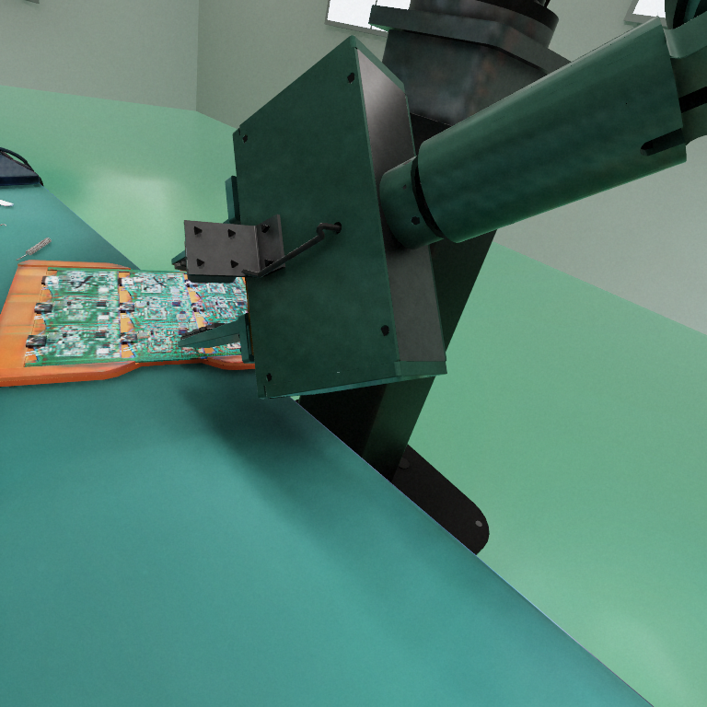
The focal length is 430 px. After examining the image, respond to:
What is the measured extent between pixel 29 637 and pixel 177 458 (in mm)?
106

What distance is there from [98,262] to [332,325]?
1.163 feet

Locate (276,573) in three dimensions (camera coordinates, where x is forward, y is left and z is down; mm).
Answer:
(222, 40, 114)

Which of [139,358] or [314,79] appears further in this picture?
[139,358]

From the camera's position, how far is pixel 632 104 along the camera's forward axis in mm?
122

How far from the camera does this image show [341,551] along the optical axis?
240 mm

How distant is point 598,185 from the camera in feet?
0.465

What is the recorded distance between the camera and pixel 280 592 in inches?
8.43

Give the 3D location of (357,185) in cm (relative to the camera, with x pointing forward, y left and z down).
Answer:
(18.1, -0.2, -7.1)

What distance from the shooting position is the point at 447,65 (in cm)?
36.5

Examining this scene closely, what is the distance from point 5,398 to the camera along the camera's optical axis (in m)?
0.274

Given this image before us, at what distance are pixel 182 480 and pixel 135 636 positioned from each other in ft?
0.275

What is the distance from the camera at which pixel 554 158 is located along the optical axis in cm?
13.7

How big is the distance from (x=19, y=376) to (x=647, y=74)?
0.356 m

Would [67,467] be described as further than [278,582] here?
Yes

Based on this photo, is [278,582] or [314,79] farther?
[278,582]

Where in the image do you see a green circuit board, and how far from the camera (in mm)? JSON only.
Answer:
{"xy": [93, 303], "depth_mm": 372}

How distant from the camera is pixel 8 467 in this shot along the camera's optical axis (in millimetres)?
236
